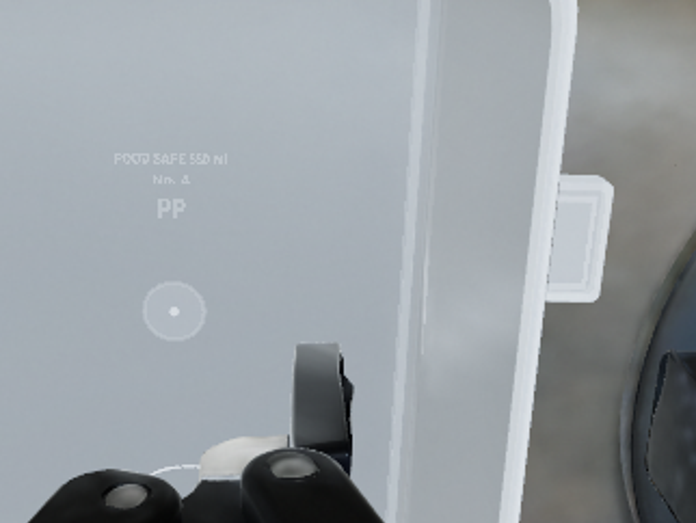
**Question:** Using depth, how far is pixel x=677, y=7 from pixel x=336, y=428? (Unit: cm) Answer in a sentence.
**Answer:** The segment joining pixel x=677, y=7 and pixel x=336, y=428 has a length of 13.5 cm.

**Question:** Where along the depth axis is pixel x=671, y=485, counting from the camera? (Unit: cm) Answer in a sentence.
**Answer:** Pixel x=671, y=485 has a depth from the camera of 15.7 cm.

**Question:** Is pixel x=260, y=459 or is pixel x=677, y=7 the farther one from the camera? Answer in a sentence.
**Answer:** In terms of distance to the camera, between pixel x=260, y=459 and pixel x=677, y=7 the larger belongs to pixel x=677, y=7.

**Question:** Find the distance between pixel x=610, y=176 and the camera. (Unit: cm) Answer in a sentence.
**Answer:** As far as I can tell, pixel x=610, y=176 is 23.1 cm from the camera.

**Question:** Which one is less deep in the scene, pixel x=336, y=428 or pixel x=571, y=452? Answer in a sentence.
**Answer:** Checking pixel x=336, y=428 against pixel x=571, y=452, the one with less depth is pixel x=336, y=428.

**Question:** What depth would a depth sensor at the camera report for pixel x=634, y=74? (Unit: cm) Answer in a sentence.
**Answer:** From where the picture was taken, pixel x=634, y=74 is about 22.4 cm away.

